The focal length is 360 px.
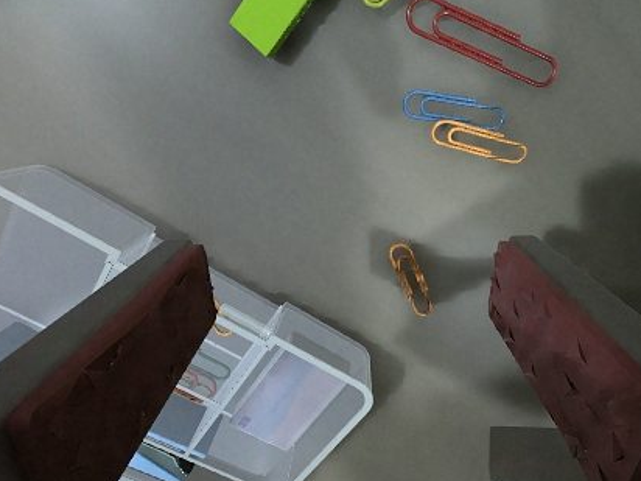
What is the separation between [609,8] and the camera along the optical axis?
0.097 m

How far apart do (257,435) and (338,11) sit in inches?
6.33

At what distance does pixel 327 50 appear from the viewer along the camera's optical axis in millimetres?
111

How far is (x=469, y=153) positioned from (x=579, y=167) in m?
0.039

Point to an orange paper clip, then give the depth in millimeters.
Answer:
(492, 134), 109 millimeters

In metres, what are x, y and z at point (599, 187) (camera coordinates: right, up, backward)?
(0.097, 0.019, -0.115)

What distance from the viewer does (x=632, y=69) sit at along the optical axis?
101 millimetres

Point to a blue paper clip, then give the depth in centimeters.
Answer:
(434,94), 10.9 centimeters

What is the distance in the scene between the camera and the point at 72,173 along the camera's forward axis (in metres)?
0.135

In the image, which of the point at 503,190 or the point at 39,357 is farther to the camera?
the point at 503,190

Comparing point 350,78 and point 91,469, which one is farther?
point 350,78

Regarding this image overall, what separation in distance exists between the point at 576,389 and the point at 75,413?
0.182 feet

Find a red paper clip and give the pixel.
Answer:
(484, 55)

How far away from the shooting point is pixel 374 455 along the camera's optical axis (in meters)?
0.174

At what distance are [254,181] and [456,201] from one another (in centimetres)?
7.1

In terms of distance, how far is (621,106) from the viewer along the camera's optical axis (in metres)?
0.105

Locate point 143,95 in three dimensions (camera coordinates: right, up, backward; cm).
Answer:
(-5.4, 4.5, -12.3)

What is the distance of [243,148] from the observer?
0.125 m

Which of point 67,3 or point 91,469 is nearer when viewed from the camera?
point 91,469

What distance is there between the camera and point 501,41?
0.340ft
